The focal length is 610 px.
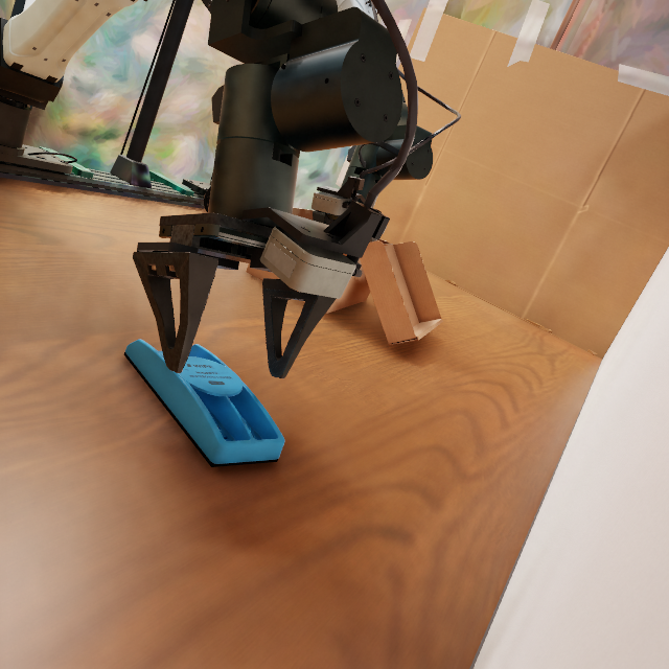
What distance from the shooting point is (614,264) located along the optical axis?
1434mm

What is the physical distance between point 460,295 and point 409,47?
0.676m

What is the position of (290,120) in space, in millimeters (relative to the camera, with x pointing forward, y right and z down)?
(371, -27, -129)

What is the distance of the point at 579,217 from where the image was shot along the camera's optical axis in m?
1.459

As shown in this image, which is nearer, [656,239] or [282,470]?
[282,470]

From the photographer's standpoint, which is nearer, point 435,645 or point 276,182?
point 435,645

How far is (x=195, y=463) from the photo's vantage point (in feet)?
1.240

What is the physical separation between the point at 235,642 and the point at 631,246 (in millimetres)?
1402

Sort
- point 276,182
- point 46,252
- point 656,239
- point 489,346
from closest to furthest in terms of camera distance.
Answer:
point 276,182 → point 46,252 → point 489,346 → point 656,239

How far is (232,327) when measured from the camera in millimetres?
627

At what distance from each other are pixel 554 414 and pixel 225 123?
614 mm

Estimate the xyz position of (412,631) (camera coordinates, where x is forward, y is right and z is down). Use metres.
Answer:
(0.318, 0.040, 0.154)

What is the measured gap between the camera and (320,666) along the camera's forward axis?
0.273 meters

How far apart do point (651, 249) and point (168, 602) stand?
1.415 m

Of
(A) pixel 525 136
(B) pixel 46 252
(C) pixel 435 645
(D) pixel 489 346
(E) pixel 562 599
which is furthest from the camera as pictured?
(A) pixel 525 136

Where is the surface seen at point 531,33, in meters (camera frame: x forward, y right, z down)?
(1.472, 0.473, -0.721)

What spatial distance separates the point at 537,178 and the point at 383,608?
1.363m

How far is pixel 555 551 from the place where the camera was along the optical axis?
254mm

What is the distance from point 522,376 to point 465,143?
0.821 meters

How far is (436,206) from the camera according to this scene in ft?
5.270

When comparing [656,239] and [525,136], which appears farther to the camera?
[525,136]

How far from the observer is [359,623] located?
30.8cm

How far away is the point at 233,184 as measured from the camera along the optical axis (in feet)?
1.299
